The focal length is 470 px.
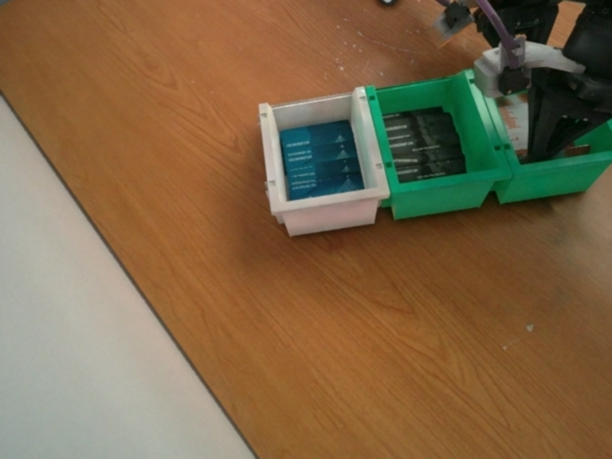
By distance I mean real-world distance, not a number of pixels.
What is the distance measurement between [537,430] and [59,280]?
42.3 centimetres

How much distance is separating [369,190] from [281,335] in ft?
0.580

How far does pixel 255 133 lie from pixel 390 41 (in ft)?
0.775

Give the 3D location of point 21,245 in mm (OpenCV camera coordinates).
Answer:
(-160, 9, 267)

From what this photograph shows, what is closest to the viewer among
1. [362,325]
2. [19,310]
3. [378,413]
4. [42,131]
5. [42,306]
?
[19,310]

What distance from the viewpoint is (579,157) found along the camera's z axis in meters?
0.467

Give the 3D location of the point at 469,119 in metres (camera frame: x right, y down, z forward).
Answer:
(0.182, -0.122, 0.528)

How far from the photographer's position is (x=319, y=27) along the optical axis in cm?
68.7

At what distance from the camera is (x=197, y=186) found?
23.10 inches

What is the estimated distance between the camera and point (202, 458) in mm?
287

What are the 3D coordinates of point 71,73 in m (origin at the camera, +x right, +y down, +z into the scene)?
(-0.340, -0.226, 0.687)

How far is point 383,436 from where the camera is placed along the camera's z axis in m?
0.448

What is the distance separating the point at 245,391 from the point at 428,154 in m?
0.331

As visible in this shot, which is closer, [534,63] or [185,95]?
[534,63]

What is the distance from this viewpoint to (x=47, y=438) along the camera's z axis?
0.484 feet

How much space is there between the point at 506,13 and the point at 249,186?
34.8 cm

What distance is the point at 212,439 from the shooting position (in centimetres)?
34.8

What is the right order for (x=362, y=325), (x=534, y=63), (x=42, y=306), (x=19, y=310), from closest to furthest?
(x=19, y=310) → (x=42, y=306) → (x=534, y=63) → (x=362, y=325)

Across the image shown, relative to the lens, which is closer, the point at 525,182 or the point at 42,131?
the point at 525,182

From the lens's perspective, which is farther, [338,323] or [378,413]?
[338,323]

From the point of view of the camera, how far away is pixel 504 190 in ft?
1.705

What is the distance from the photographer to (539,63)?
0.415 metres

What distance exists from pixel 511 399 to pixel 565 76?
30.5 centimetres
